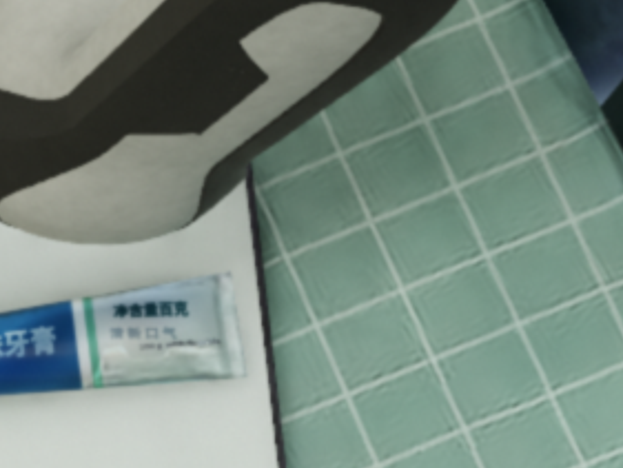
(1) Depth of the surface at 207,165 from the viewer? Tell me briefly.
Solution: Close to 52.3 centimeters.
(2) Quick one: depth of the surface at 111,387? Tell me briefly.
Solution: The depth is 87.5 centimeters.
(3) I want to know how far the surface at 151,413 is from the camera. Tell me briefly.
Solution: Approximately 88.5 centimeters.
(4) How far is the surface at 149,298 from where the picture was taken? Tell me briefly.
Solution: The surface at 149,298 sits about 88.3 centimeters away.
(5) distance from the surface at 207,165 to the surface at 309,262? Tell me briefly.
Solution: Around 38.5 centimeters, point to point.
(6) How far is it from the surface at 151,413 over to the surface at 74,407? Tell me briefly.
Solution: It's about 3.9 centimeters.
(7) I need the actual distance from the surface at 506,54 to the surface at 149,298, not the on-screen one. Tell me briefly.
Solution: Approximately 22.6 centimeters.
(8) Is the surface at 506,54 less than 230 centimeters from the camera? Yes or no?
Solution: yes
